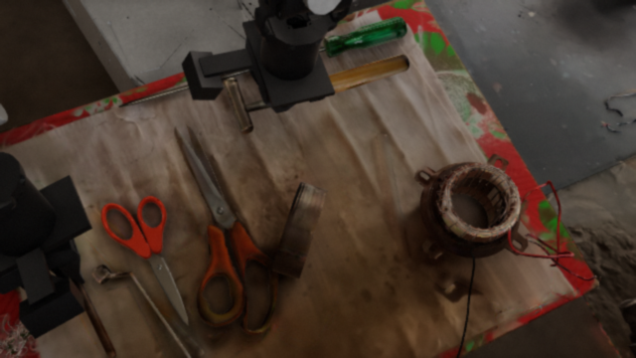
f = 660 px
Of pixel (543, 54) and the green handled screwdriver @ (386, 35), the one farther from the camera is pixel (543, 54).
Looking through the camera, the wooden handled hammer @ (389, 64) is about 77.2 centimetres away.
The brown wound stator @ (455, 179) lies at a distance from the wooden handled hammer @ (389, 64) of about 17.4 centimetres.
From where the picture was taken, the small orange handled scissors @ (152, 235) is about 70.3 centimetres away.
From the lens, pixel (258, 155) is about 76.3 centimetres away.
